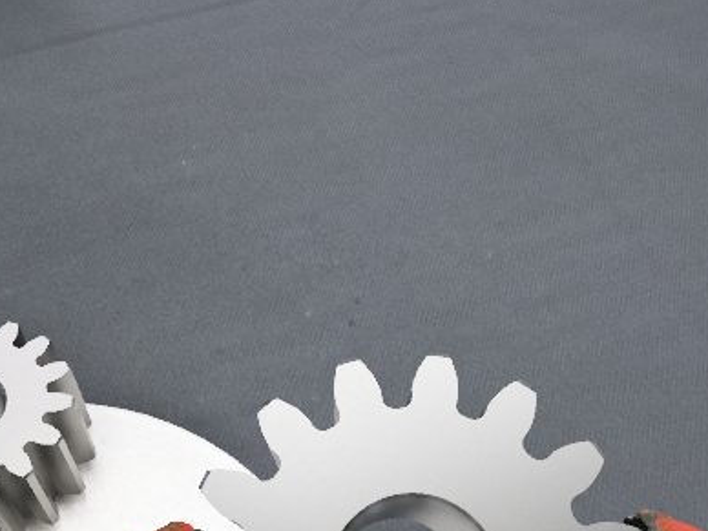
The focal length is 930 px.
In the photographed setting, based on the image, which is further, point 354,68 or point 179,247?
point 354,68

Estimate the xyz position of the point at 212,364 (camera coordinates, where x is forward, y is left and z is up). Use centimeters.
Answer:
(23.6, 3.6, -2.5)

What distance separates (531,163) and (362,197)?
0.054m

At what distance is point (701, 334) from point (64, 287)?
6.72 inches

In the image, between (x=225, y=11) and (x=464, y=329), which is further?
(x=225, y=11)

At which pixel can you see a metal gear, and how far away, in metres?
(411, 473), 0.084 metres

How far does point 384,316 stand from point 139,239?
0.236ft

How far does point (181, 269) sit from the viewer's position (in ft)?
0.831

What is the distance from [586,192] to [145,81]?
0.142 m

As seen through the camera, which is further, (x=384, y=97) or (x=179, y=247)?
(x=384, y=97)

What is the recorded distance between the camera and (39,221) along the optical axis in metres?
0.261

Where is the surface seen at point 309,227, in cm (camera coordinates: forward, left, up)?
(26.4, 1.3, 1.1)

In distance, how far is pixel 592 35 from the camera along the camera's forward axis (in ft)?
1.051

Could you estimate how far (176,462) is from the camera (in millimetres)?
211

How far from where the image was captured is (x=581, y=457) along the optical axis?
3.36 inches

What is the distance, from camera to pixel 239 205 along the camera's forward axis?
268mm

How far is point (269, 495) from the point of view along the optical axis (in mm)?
84

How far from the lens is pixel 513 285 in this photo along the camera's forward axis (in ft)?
0.836
